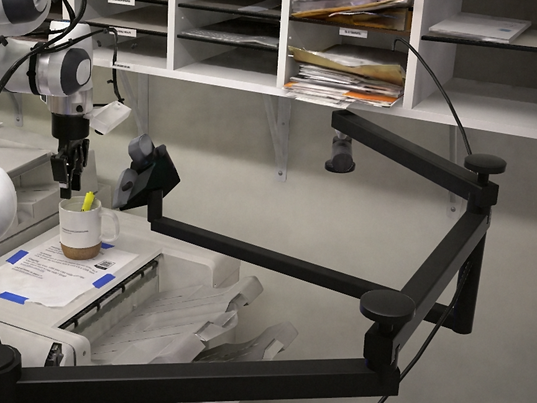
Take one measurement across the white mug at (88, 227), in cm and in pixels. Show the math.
True size: about 12.6 cm
Edge pixels: (59, 229), (119, 226)
Size in the image = sqrt((119 - 59)^2 + (229 - 226)^2) = 60 px
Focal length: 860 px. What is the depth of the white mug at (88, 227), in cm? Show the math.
Distance = focal length * true size / size in the image = 860 * 12.6 / 60 = 180.6 cm
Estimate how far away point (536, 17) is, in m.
1.683
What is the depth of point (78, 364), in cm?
151.9
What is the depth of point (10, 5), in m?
1.156
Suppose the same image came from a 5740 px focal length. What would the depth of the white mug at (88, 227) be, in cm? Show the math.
Distance = focal length * true size / size in the image = 5740 * 12.6 / 60 = 1205.4 cm
